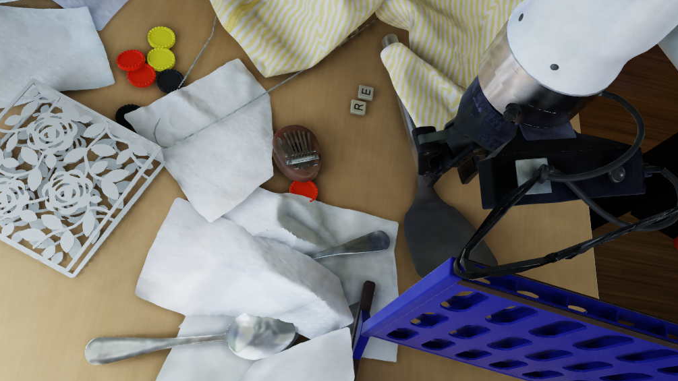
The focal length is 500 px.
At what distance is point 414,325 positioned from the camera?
1.363ft

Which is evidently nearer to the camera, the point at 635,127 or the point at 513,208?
the point at 513,208

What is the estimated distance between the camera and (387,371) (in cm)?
51.2

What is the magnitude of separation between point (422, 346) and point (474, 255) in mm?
124

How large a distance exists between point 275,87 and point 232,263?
23.8 cm

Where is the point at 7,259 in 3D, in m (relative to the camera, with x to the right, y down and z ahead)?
(-0.324, 0.068, 0.480)

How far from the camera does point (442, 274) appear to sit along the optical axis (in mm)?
314

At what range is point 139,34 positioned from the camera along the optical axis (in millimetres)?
613

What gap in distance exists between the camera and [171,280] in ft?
1.61

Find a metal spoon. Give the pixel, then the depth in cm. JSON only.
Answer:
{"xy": [247, 336], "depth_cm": 49.4}

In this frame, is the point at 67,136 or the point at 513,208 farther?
the point at 513,208

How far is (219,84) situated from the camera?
604mm

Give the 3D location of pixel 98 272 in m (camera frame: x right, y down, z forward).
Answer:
(-0.241, 0.083, 0.492)

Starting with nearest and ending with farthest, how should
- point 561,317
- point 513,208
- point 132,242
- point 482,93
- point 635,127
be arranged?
point 561,317 < point 482,93 < point 132,242 < point 513,208 < point 635,127

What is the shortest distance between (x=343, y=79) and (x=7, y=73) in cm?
38.9

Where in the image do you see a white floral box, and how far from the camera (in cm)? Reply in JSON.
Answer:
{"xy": [6, 163], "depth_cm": 48.5}

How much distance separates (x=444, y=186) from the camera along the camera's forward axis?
0.61m

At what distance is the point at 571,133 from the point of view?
0.39 meters

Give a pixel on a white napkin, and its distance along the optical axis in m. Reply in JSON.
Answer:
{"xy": [216, 164], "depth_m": 0.559}

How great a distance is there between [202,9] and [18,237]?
353mm
